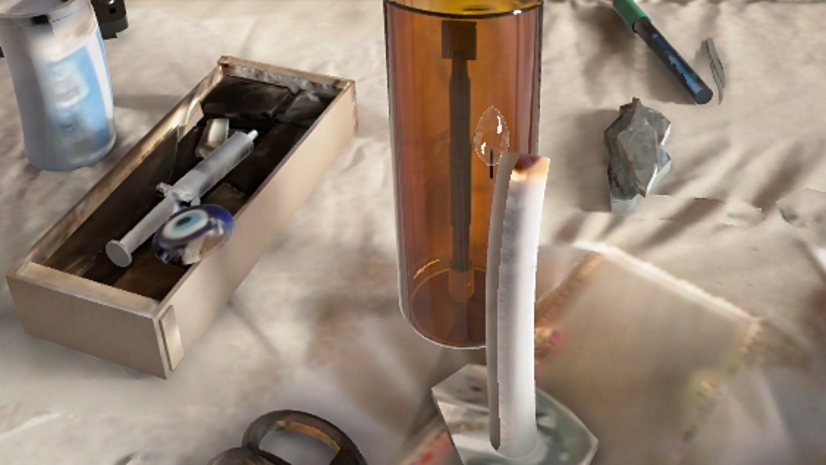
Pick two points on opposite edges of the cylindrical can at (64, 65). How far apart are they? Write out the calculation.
True size ≈ 5.6 cm
Opposite edges: (12, 82), (105, 52)
Size in pixels = √((105 - 12)² + (82 - 52)²) = 98 px
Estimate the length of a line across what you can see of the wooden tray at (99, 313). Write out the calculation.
True size ≈ 10.0 cm
Opposite edges: (123, 156), (259, 260)
Size in pixels = √((259 - 123)² + (260 - 156)²) = 171 px
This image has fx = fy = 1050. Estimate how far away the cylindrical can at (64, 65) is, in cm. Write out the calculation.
Depth = focal length · true size / size in pixels = 1050 · 5.6 / 98 = 60.0 cm
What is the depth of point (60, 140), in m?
0.637
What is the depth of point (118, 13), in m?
0.788
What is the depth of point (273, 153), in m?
0.605
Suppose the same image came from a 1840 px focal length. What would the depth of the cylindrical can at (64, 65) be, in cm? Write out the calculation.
Depth = focal length · true size / size in pixels = 1840 · 5.6 / 98 = 105.1 cm
